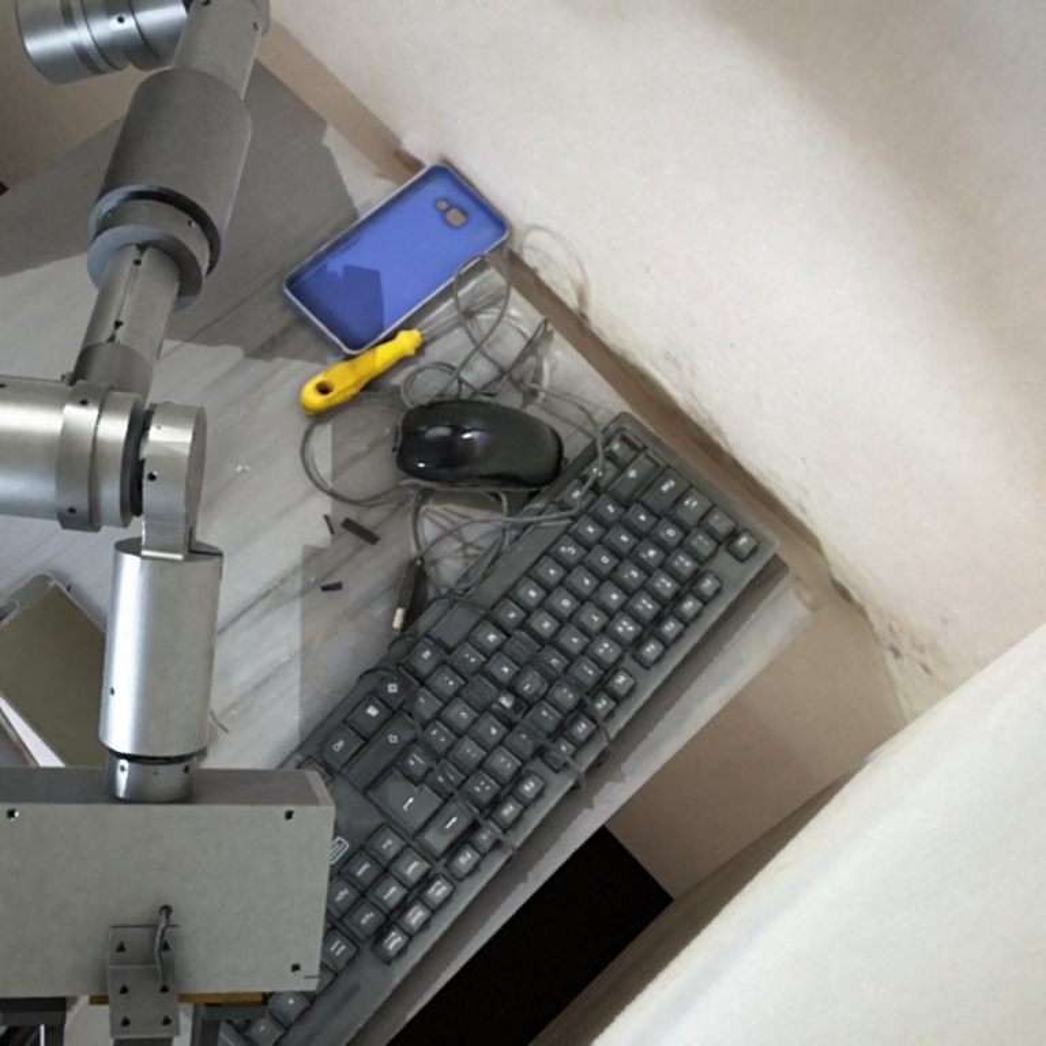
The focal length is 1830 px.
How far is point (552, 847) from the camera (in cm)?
104.8
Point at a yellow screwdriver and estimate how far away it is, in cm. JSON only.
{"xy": [357, 373], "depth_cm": 112.4}
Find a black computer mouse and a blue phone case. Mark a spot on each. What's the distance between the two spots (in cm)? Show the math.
Black computer mouse: at (516, 456), depth ≈ 109.5 cm
Blue phone case: at (362, 274), depth ≈ 116.4 cm
Difference across the image ≈ 15.4 cm
Depth difference = 116.4 − 109.5 = 6.9 cm
Distance = √(difference across the image² + depth difference²) = √(15.4² + 6.9²) = 16.9 cm
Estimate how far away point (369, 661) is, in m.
1.072
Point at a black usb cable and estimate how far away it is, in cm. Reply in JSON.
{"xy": [406, 583], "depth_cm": 107.7}
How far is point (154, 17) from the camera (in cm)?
95.6
